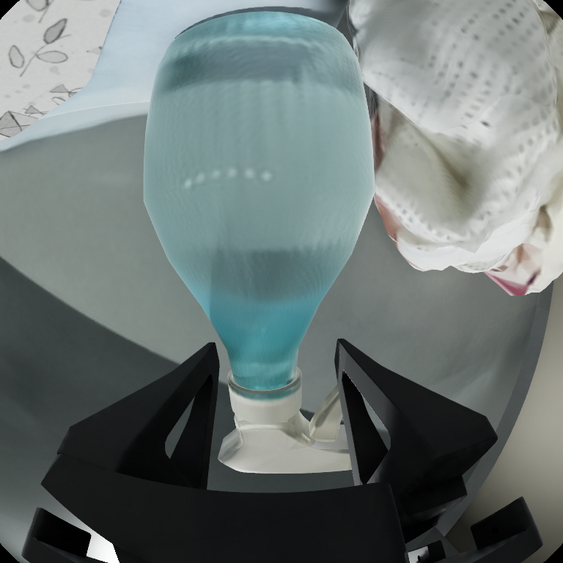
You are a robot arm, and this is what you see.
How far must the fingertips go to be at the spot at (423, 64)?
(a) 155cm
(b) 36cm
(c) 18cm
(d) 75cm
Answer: c
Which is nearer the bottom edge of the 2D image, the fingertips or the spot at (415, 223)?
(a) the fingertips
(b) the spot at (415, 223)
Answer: a
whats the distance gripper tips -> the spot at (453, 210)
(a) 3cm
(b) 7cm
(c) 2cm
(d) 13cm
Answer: d
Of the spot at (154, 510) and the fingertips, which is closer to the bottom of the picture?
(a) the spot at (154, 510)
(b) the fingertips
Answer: a
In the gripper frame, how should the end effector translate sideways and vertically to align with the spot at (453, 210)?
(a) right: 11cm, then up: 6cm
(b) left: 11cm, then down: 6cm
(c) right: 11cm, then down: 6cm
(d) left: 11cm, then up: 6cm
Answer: a
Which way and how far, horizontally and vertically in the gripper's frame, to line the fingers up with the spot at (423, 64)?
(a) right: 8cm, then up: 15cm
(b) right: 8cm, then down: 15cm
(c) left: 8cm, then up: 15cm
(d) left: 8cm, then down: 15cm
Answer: a
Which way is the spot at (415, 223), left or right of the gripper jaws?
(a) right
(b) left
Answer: a
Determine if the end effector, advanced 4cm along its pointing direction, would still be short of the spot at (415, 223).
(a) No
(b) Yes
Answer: b
